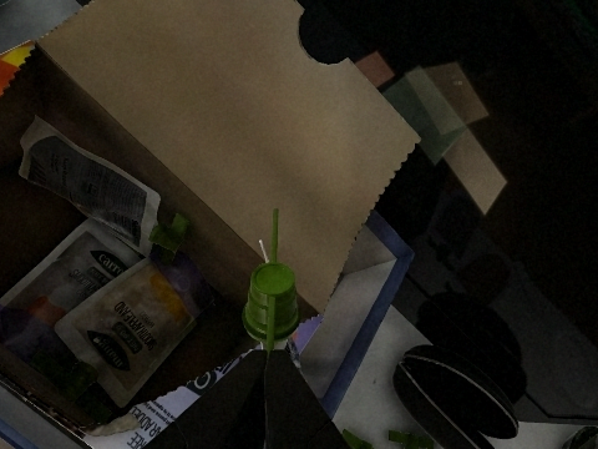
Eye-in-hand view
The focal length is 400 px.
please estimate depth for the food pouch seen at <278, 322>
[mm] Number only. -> 118
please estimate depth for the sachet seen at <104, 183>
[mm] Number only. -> 294
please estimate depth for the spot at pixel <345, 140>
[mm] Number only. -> 183
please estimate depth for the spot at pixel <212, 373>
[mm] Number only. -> 227
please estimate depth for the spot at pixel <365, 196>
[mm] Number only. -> 199
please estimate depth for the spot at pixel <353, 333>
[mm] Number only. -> 340
